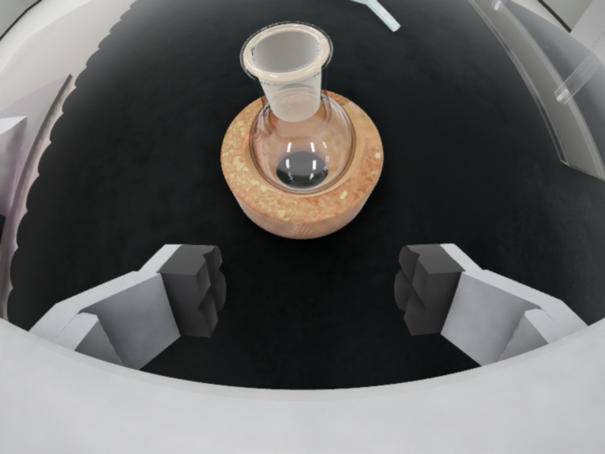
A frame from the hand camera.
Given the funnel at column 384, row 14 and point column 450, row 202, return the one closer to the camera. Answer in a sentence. The closer one is point column 450, row 202.
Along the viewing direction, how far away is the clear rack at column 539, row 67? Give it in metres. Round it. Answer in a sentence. It's roughly 0.19 m from the lens.
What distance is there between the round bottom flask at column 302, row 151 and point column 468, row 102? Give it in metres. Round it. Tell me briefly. Estimated: 0.17 m.
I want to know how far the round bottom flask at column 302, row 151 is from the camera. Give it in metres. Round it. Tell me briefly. Roughly 0.10 m.
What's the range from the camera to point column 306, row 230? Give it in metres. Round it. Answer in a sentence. It's about 0.12 m away.
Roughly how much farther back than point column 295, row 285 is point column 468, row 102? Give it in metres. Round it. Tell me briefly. About 0.04 m.
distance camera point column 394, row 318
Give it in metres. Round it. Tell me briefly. Approximately 0.13 m.
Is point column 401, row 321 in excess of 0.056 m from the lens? Yes.
